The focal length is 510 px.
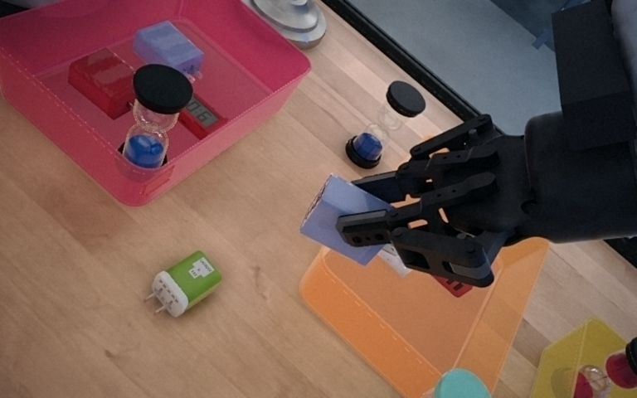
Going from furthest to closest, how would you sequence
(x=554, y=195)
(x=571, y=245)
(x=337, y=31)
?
(x=337, y=31), (x=571, y=245), (x=554, y=195)

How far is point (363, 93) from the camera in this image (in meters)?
0.69

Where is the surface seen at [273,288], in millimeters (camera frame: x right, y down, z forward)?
(-41, 81, 455)

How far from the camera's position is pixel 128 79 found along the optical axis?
1.569 ft

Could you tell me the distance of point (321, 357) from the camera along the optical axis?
437mm

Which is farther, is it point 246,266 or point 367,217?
point 246,266

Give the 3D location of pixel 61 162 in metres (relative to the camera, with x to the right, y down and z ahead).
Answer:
(-0.220, -0.032, 0.435)

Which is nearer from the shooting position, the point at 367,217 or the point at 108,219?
the point at 367,217

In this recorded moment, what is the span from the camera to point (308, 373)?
42.4cm

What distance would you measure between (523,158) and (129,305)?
0.989ft

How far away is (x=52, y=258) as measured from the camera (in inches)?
15.22

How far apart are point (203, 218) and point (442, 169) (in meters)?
0.23

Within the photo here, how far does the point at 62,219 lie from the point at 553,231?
0.36 meters

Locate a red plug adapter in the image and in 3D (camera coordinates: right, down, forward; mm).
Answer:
[106, 68], at (-198, -122, 474)

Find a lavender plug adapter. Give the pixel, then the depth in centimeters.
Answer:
[182, 50], 53.2 centimeters

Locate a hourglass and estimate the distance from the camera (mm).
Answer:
[367,156], 590 mm

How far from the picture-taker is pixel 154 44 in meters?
0.52

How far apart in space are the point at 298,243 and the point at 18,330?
9.52 inches

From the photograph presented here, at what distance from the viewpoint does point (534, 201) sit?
0.894 ft

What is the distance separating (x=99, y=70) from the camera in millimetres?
469
